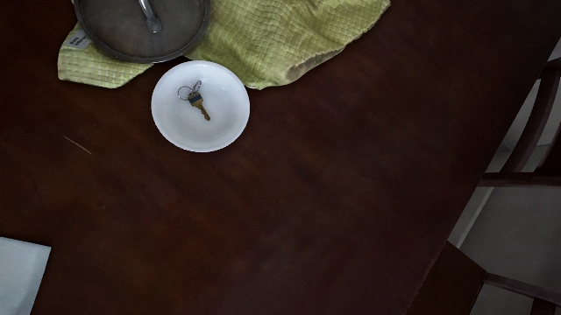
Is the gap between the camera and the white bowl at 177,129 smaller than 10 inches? no
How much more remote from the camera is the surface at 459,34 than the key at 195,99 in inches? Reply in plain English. Estimated 5.4 inches.
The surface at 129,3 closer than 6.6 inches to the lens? no
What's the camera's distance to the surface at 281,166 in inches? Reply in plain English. 17.9 inches or so.
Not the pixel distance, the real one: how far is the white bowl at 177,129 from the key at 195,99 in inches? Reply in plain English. About 2.2 inches apart.
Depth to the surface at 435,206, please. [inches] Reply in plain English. Looks like 19.9 inches.
